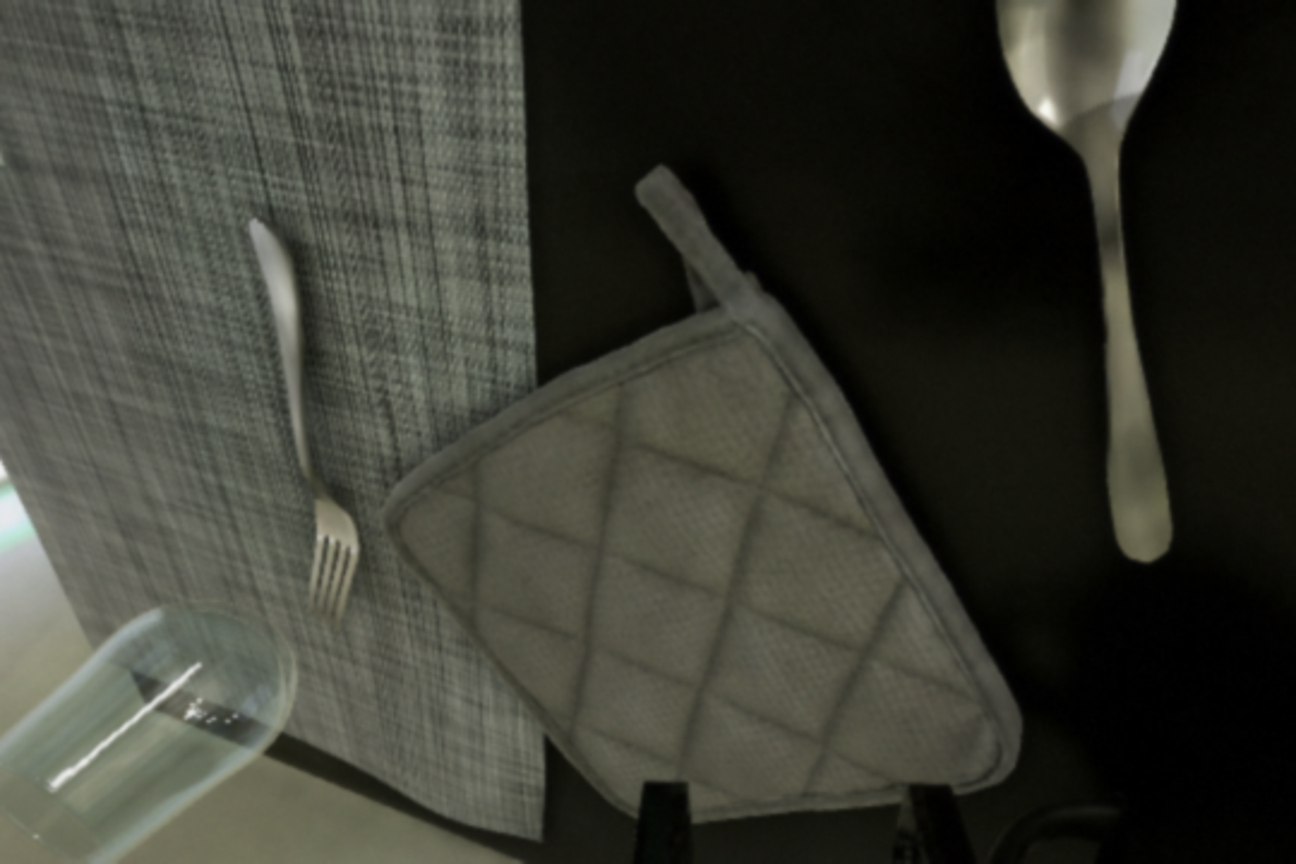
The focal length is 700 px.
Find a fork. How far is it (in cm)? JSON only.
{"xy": [327, 505], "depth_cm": 31.0}
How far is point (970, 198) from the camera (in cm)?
18.0
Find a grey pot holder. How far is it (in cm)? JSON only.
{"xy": [687, 596], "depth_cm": 26.3}
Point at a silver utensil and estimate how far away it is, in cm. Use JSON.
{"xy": [1052, 46], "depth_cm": 15.8}
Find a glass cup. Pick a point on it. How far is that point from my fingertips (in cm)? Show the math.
Where the fingertips would meet: at (793, 814), depth ≈ 11.4 cm
Glass cup: at (142, 682), depth ≈ 30.9 cm
Ahead = object depth − fingertip depth = 30.9 − 11.4 = 19.5 cm
Right of the fingertips ≈ -26.7 cm
Down from the fingertips ≈ 4.8 cm
Straight-line distance = √(ahead² + right² + down²) = √(19.5² + (-26.7)² + 4.8²) = 33.4 cm
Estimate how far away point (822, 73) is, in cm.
17.7
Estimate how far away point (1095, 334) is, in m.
0.186
